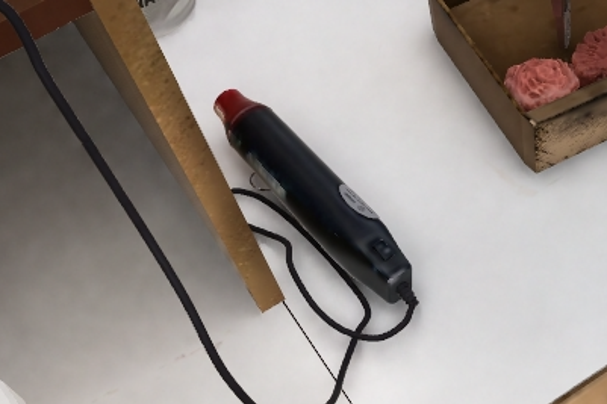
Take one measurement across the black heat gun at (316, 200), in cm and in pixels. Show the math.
True size ~ 4.3 cm
Edge pixels: (298, 219), (339, 178)
Apparent size = sqrt((339 - 298)**2 + (219 - 178)**2) = 58 px
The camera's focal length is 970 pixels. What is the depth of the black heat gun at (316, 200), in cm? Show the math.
Depth = focal length * true size / apparent size = 970 * 4.3 / 58 = 71.9 cm
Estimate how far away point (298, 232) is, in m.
0.751
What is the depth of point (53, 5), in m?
0.461
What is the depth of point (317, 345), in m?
0.696
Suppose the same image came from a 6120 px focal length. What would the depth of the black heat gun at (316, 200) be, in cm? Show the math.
Depth = focal length * true size / apparent size = 6120 * 4.3 / 58 = 453.7 cm
